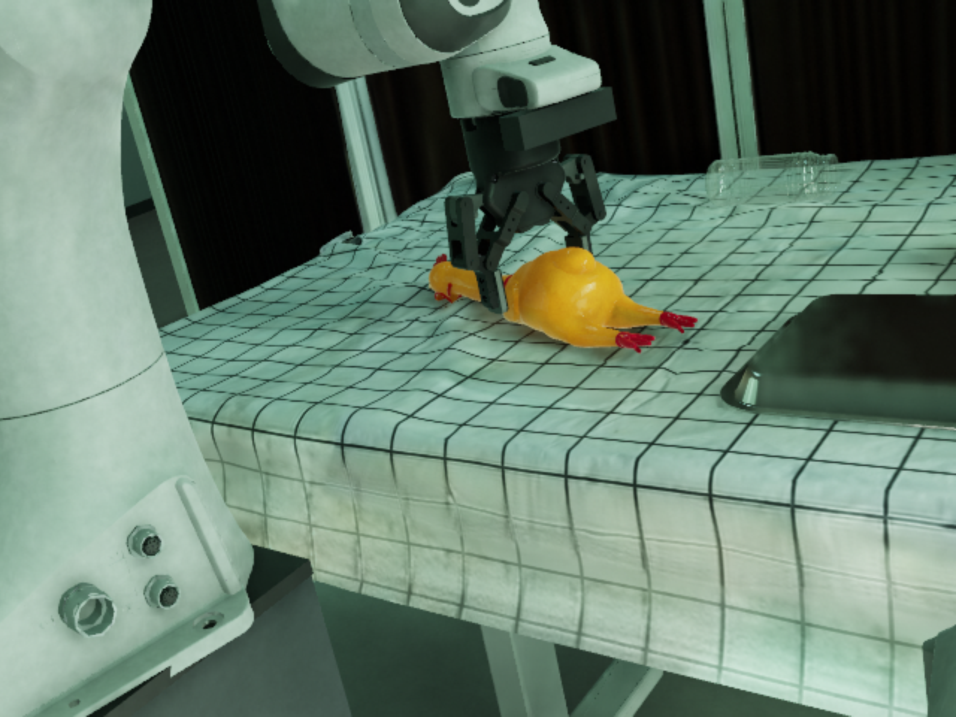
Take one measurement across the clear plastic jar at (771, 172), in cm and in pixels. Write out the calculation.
Real size ≈ 4.9 cm
Edges: (770, 155), (774, 202)
Size in the image = √((774 − 770)² + (202 − 155)²) = 47 px
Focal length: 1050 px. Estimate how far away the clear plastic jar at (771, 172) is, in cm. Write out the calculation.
Depth = focal length × real size / size in the image = 1050 × 4.9 / 47 = 109.5 cm
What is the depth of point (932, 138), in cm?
118.9
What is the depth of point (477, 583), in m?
0.749
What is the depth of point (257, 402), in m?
0.867
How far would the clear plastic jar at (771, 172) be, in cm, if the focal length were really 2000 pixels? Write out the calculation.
Depth = focal length × real size / size in the image = 2000 × 4.9 / 47 = 208.5 cm
